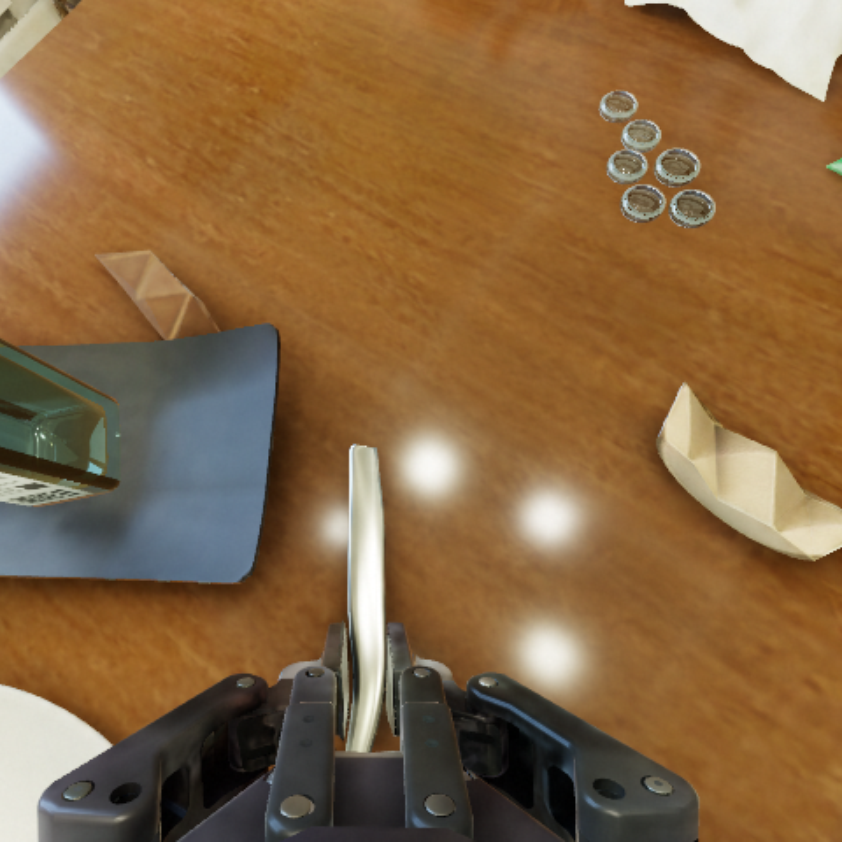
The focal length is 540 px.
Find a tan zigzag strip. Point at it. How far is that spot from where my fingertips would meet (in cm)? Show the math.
Where the fingertips would meet: at (368, 650), depth ≈ 19.8 cm
Tan zigzag strip: at (718, 476), depth ≈ 19.8 cm
Forward = object depth - fingertip depth = 19.8 - 19.8 = 0.0 cm
Right of the fingertips ≈ 12.9 cm
Down from the fingertips ≈ -6.4 cm
Distance = √(forward² + right² + down²) = √(0.0² + 12.9² + (-6.4)²) = 14.4 cm
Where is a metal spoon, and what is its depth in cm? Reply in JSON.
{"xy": [369, 641], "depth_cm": 19.3}
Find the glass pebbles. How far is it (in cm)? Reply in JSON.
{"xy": [611, 106], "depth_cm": 26.1}
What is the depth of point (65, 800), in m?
0.105
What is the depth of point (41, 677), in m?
0.217
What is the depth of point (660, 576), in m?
0.201
